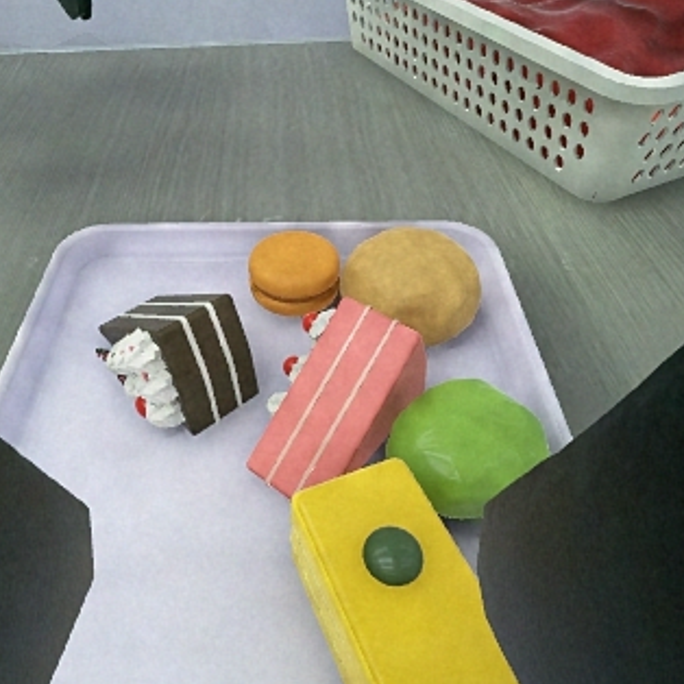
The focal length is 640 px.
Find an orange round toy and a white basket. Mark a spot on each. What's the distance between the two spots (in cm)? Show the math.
Orange round toy: pixel (299, 277), depth: about 26.7 cm
White basket: pixel (626, 94), depth: about 28.6 cm
Difference in the image plane: about 16.8 cm
Depth difference = 28.6 - 26.7 = 1.9 cm
Distance = sqrt(difference in the image plane^2 + depth difference^2) = sqrt(16.8^2 + 1.9^2) = 16.9 cm
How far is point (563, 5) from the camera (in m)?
0.432
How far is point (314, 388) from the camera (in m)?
0.221
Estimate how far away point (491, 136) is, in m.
0.395
